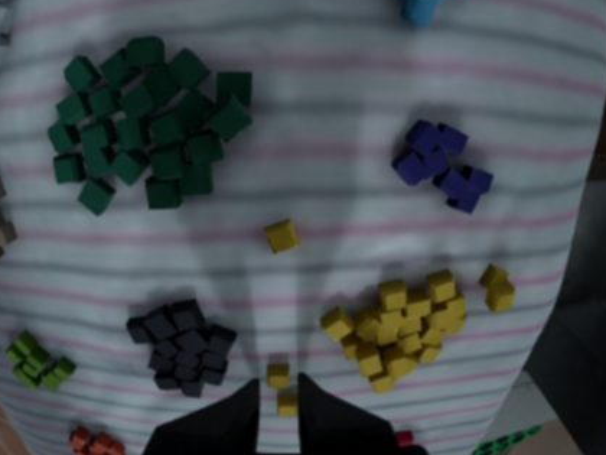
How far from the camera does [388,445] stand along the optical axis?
0.076m

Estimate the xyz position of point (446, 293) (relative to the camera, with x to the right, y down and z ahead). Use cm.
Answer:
(5.7, 2.7, 13.4)

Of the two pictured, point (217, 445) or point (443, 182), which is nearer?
point (217, 445)

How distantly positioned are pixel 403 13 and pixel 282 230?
0.084m

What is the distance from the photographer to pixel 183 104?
106 mm

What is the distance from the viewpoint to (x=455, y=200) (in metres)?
0.122

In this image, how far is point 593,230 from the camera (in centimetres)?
38.2

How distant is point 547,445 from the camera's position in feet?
3.346

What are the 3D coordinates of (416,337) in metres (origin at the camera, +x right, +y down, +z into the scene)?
(0.049, 0.047, 0.145)

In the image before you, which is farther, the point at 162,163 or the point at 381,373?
the point at 381,373

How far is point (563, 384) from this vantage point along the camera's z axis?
14.40 inches

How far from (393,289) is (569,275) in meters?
0.436

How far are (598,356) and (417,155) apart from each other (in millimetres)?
429

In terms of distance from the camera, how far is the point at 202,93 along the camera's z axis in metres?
0.110

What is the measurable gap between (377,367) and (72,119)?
0.485ft

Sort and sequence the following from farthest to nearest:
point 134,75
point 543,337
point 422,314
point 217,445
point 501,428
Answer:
point 501,428 → point 543,337 → point 422,314 → point 134,75 → point 217,445

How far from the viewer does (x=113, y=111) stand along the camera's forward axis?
0.104 metres

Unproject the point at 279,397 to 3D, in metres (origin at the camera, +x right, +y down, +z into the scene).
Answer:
(-0.011, 0.082, 0.160)

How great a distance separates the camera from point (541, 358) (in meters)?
0.424

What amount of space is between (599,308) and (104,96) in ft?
2.029

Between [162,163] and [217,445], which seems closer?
[217,445]

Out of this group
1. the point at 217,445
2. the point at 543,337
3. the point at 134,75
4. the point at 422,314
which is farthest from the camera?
the point at 543,337
